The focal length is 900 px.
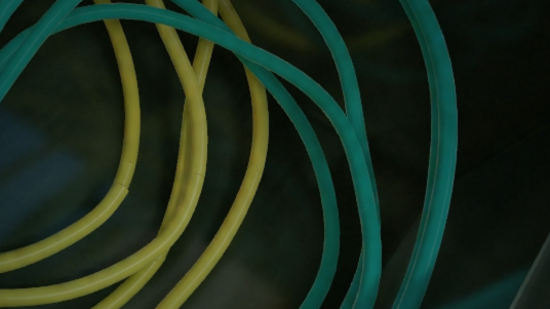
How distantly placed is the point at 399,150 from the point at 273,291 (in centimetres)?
4.0

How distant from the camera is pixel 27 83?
177 millimetres

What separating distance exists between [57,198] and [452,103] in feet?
0.24

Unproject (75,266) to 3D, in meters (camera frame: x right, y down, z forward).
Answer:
(-0.035, 0.019, 0.156)

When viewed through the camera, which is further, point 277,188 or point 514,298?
point 277,188

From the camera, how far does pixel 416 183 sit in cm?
18.0

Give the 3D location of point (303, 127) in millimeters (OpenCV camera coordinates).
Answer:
(5, -5, 170)

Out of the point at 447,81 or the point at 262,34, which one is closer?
the point at 447,81

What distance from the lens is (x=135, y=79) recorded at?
6.94 inches

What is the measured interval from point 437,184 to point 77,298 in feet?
0.21

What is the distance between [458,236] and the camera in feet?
0.48

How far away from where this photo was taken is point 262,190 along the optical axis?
17.2 cm

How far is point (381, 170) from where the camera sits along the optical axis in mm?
180

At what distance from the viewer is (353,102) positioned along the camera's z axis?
0.506 feet

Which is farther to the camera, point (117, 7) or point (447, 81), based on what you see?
point (117, 7)

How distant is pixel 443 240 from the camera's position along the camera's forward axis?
15.1 centimetres

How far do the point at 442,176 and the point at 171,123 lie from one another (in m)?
0.07

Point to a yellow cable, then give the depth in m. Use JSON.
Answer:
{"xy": [191, 174], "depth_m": 0.159}
